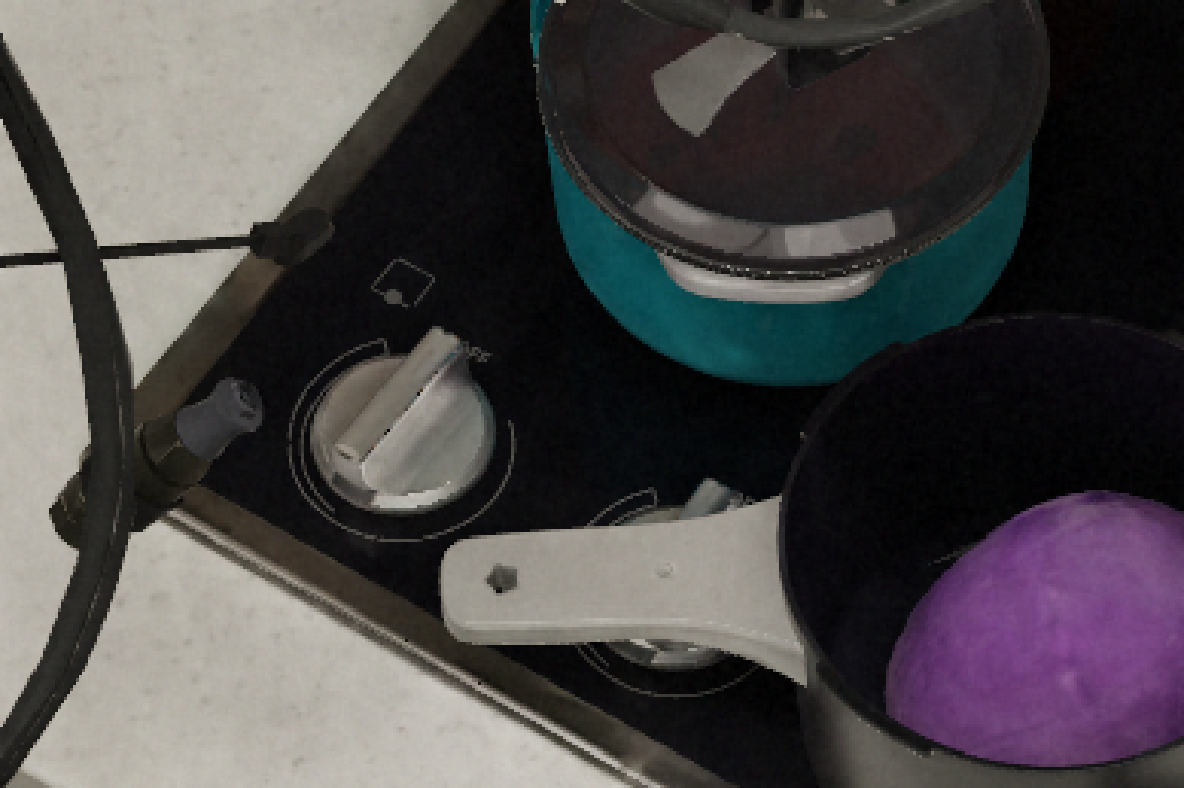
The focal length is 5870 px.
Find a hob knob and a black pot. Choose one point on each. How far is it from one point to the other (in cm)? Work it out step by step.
Hob knob: at (409, 442), depth ≈ 132.9 cm
Black pot: at (923, 418), depth ≈ 128.2 cm
Offset in the image plane ≈ 11.7 cm
Depth offset = 132.9 - 128.2 = 4.7 cm
Straight-line distance = √(offset in the image plane² + depth offset²) = √(11.7² + 4.7²) = 12.6 cm
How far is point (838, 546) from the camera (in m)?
1.29
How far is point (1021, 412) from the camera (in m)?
1.29
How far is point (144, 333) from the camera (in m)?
1.36
